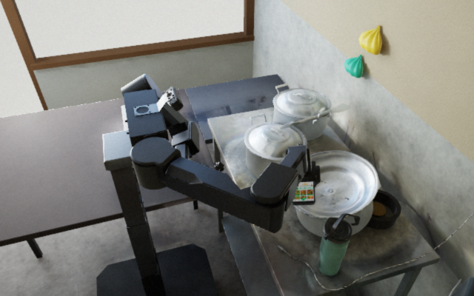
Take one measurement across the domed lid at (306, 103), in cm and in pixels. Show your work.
True span ≈ 27.1 cm
Opposite edges: (273, 103), (331, 103)
Span in pixels = 331 - 273 = 58 px
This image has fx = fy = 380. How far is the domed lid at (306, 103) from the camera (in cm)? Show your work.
Depth = focal length × true span / span in pixels = 380 × 27.1 / 58 = 177.6 cm
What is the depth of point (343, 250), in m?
1.20
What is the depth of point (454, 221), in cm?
138.0
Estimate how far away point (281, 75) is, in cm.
271.9
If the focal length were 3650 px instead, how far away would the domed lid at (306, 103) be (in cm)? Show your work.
Depth = focal length × true span / span in pixels = 3650 × 27.1 / 58 = 1705.4 cm
